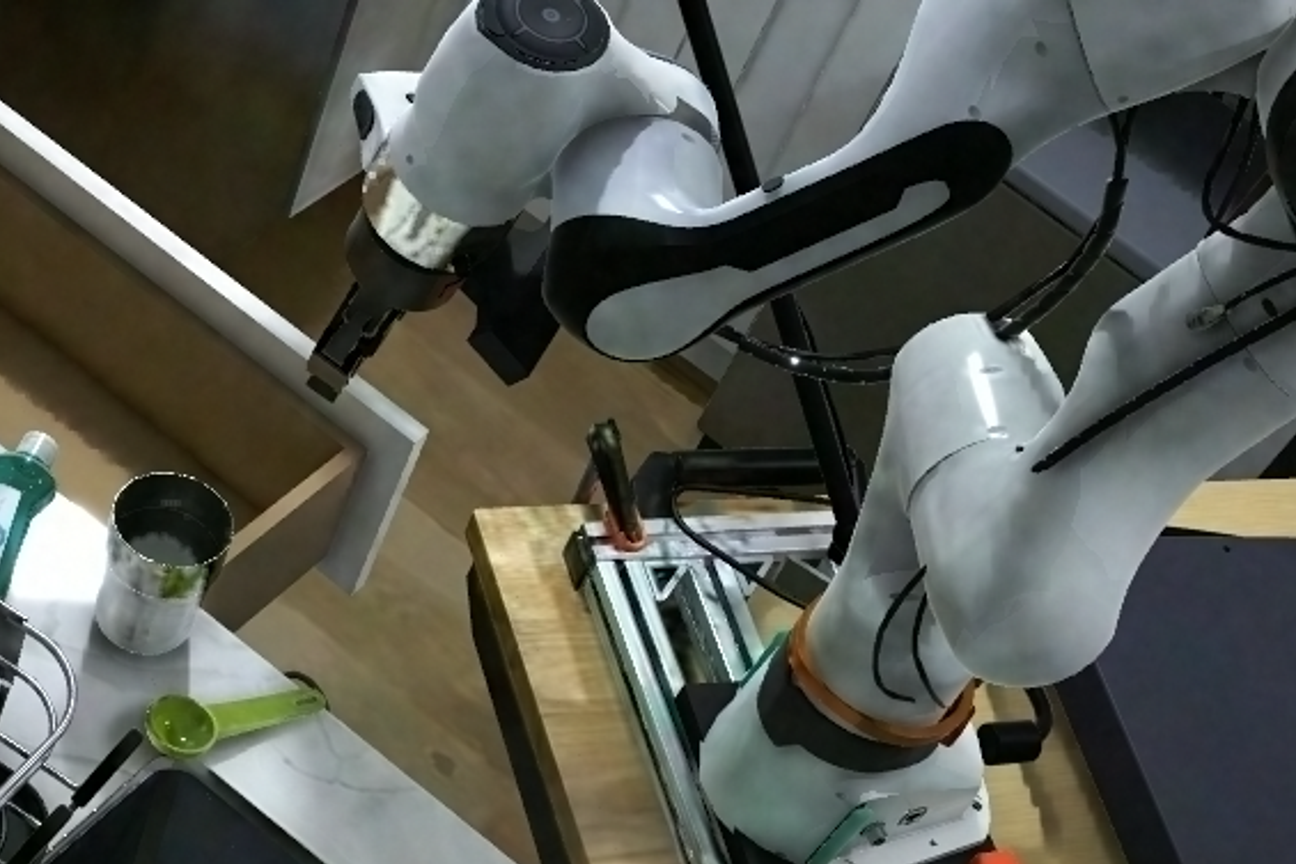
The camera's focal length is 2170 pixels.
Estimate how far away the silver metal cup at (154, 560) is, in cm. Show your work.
Physical span ≈ 10.7 cm
Opposite edges: (113, 641), (196, 479)
Span in the image = √((196 − 113)² + (641 − 479)²) = 182 px
Depth = focal length × physical span ÷ span in the image = 2170 × 10.7 ÷ 182 = 127.6 cm
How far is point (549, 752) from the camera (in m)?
1.573
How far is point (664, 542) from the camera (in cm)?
167.7
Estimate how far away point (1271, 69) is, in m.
1.096
